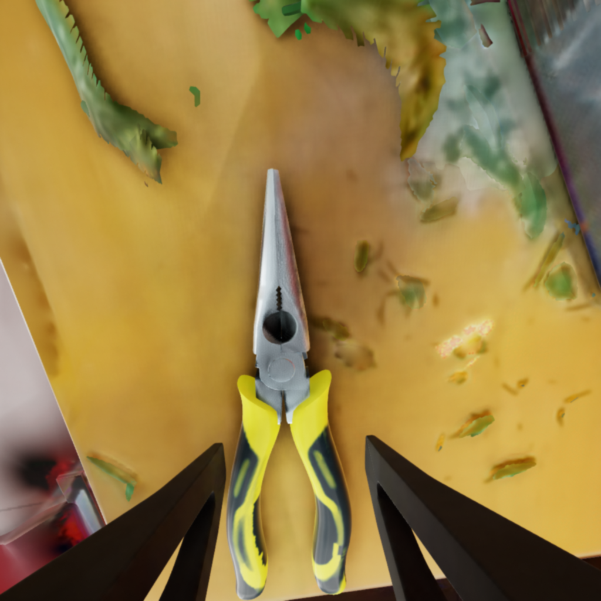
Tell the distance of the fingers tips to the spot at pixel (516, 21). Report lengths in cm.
Close to 14.7 centimetres.
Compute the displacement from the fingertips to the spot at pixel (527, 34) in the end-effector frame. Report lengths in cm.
The fingertips need to go 6.5 centimetres right, 12.9 centimetres up and 0.7 centimetres forward.
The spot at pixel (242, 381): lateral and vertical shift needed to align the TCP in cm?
Move 1.8 centimetres left and 2.6 centimetres up to align with the spot at pixel (242, 381).
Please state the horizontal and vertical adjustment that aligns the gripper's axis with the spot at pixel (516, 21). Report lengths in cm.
To center the spot at pixel (516, 21) on the tool axis, the gripper moves 6.2 centimetres right and 13.3 centimetres up.
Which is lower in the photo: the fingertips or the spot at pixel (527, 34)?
The fingertips are lower in the photo.
